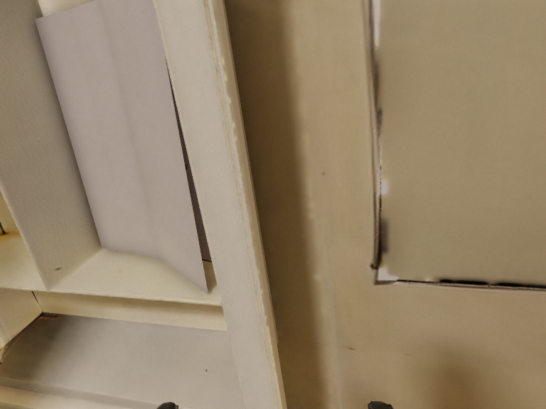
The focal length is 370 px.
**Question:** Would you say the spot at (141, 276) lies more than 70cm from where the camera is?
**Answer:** no

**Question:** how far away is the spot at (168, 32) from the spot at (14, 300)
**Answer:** 41.5cm

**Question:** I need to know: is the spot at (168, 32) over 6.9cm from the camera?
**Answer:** yes

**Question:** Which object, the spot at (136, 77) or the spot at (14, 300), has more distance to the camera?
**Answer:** the spot at (14, 300)

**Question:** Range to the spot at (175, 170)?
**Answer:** 24.5cm

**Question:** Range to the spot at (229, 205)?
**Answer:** 18.8cm

